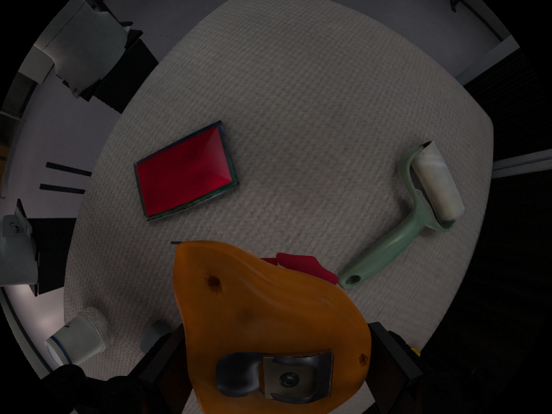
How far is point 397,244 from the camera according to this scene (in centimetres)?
17.9

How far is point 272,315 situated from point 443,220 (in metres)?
0.255

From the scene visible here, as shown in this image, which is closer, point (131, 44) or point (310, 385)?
point (310, 385)

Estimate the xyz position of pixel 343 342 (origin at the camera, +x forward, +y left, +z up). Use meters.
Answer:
(0.049, -0.020, -0.041)

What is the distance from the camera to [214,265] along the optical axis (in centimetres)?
5.3

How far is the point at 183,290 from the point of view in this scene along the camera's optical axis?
0.169 ft

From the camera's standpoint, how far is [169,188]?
0.656 ft

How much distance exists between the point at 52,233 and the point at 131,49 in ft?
1.581

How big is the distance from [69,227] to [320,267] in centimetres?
68.4

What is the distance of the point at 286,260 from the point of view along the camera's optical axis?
2.47 inches

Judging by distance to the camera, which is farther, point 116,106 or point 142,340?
point 116,106

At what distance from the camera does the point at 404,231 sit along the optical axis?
179 millimetres

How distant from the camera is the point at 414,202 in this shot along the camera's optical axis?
186 mm

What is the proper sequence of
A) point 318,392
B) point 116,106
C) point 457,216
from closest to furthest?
point 318,392 → point 457,216 → point 116,106

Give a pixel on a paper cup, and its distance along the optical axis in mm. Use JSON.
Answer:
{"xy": [95, 343], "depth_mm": 162}

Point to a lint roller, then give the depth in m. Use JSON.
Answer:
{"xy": [446, 194], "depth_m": 0.177}

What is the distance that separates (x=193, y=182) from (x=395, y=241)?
22.0 centimetres

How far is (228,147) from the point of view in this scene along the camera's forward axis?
0.204 metres

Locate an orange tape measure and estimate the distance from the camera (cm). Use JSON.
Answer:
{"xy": [235, 301], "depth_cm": 5.0}

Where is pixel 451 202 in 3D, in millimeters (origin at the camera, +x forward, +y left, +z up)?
(176, -208, 6)
